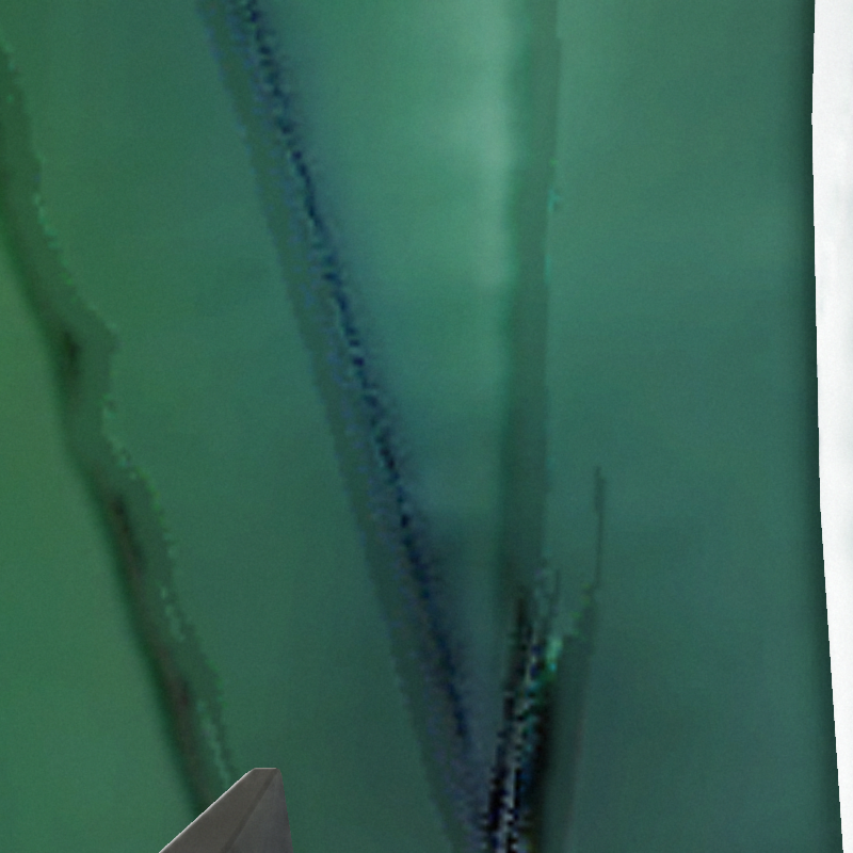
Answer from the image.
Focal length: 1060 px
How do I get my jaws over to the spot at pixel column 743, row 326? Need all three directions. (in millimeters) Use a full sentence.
The hand-frame displacement from the fingertips to the spot at pixel column 743, row 326 is 32 millimeters to the right, 23 millimeters up and 85 millimeters forward.
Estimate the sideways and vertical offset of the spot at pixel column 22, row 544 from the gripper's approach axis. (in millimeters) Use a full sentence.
To line the gripper up with the spot at pixel column 22, row 544 in its own frame, it should move 89 millimeters to the left and 11 millimeters down.
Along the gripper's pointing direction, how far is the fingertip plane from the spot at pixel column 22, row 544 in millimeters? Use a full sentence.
The along-axis distance from the fingertips to the spot at pixel column 22, row 544 works out to 70 millimeters.
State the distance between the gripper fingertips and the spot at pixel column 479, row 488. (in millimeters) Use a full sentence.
The straight-line distance between the gripper tips and the spot at pixel column 479, row 488 is 75 millimeters.
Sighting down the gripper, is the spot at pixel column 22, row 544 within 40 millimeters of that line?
No.
